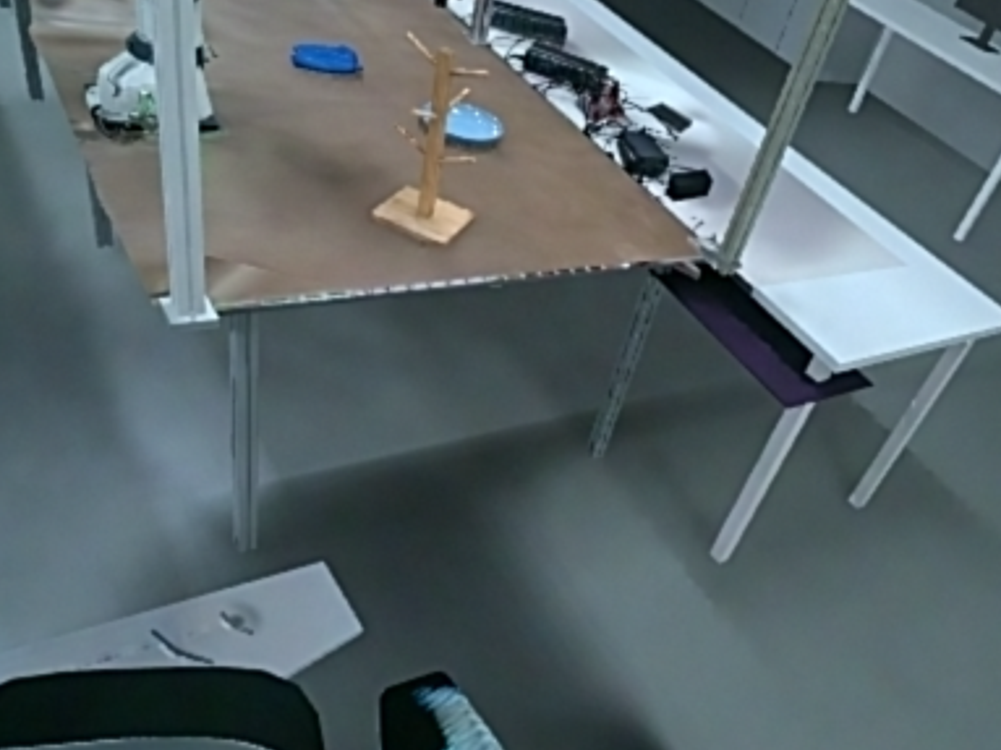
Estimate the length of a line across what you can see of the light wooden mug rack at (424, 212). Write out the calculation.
Real size: about 35.2 cm
Edges: (419, 240), (454, 50)
Apparent size = sqrt((454 - 419)^2 + (240 - 50)^2) = 193 px
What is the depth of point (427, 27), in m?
2.579
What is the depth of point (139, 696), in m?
1.195
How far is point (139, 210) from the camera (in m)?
1.519
